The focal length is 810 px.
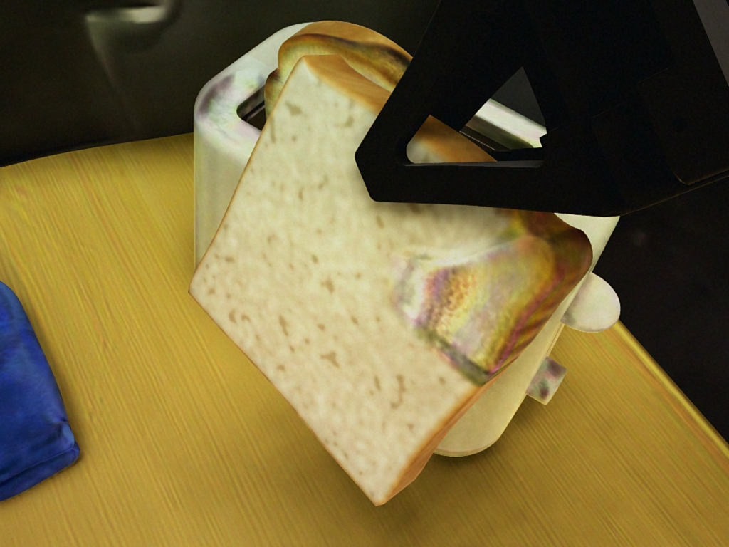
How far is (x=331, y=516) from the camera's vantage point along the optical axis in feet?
1.501

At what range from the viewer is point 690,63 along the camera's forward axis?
129 millimetres

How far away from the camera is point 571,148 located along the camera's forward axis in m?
0.163

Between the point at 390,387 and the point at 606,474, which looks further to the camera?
the point at 606,474

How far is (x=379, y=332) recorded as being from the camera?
235 millimetres

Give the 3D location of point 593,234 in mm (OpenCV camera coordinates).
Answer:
(112, -19, 397)

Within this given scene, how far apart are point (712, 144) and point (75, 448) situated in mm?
403

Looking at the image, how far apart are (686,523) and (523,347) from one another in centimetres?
32.9

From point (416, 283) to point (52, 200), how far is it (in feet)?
1.392

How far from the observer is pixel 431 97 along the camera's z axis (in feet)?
0.646

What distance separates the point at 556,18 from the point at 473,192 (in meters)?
0.047

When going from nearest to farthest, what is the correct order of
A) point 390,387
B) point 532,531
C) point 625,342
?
point 390,387 < point 532,531 < point 625,342

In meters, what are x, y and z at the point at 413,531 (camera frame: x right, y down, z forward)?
(0.028, 0.146, 0.458)

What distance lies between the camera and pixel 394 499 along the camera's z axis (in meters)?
0.469

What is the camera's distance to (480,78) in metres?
0.219

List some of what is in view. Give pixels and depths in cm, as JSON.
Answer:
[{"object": "bread slice", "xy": [384, 323], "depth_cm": 23.3}]

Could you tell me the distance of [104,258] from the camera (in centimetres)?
54.6

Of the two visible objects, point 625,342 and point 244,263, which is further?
point 625,342
